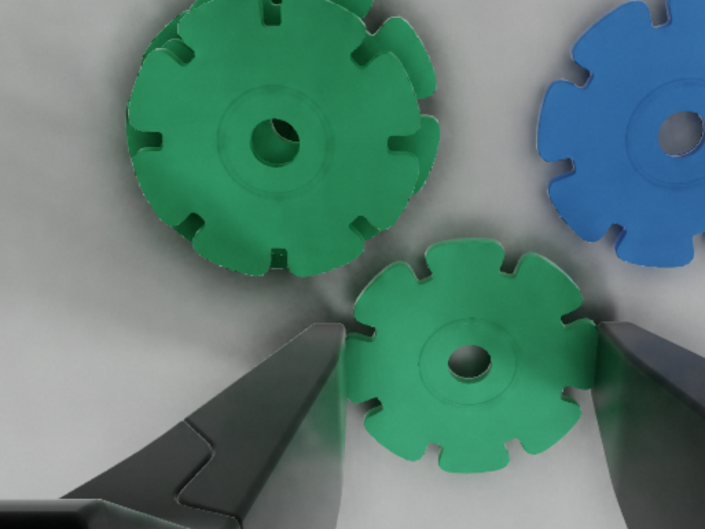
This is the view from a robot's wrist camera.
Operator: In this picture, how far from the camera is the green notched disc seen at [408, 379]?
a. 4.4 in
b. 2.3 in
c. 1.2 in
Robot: a
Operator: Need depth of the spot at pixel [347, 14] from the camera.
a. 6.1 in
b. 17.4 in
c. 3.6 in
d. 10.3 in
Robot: c
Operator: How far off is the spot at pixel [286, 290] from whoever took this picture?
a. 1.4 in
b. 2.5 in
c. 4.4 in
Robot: c
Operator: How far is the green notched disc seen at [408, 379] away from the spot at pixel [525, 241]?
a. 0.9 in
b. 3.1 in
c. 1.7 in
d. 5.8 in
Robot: a
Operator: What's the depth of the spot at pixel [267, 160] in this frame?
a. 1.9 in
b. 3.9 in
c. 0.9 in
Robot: b
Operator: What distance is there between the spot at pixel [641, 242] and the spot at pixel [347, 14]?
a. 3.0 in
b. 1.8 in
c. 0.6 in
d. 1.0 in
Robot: b
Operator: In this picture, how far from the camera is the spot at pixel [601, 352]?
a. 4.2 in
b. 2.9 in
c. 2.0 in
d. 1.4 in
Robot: a
